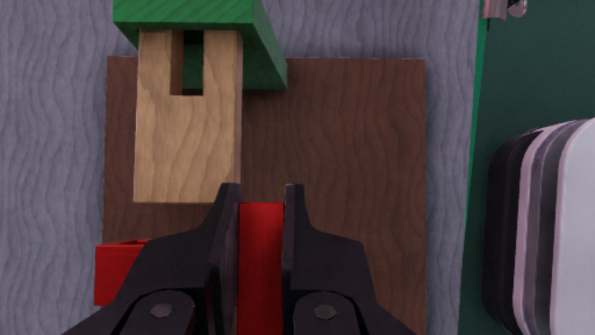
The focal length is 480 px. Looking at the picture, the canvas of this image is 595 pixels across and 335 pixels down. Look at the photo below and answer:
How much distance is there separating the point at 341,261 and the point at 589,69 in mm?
1263

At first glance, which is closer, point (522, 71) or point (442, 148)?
point (442, 148)

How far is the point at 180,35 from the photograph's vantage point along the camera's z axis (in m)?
0.17

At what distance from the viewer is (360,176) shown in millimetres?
261

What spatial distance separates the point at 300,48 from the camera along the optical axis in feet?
0.90

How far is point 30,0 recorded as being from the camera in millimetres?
275

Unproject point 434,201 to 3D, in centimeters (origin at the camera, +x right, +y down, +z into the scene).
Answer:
(7.8, 1.9, 27.1)

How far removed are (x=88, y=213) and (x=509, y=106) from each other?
3.484ft

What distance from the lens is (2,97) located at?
0.27 m

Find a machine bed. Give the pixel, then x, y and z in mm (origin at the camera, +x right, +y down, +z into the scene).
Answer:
(209, 134), at (-30, -11, 161)

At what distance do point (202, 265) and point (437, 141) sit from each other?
0.696ft

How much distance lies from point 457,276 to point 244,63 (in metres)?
0.17

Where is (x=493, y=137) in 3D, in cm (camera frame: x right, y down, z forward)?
(45.8, -6.9, 111.6)

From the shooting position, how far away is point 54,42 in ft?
0.90

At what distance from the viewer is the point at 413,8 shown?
0.903ft

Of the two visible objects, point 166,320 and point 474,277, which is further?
point 474,277

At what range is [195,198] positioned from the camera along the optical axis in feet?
0.52

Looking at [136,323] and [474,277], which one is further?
[474,277]
